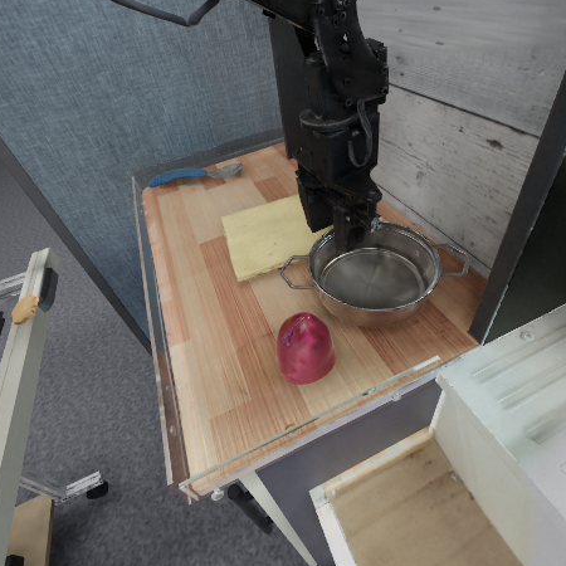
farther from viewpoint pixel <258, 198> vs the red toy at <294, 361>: pixel <258, 198>
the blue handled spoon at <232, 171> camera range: 45.5 cm
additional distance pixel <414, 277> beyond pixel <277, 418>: 5.8 cm
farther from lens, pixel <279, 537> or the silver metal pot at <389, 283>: pixel <279, 537>
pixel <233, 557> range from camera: 67.4 cm
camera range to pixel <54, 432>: 89.9 cm
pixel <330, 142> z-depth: 21.8 cm
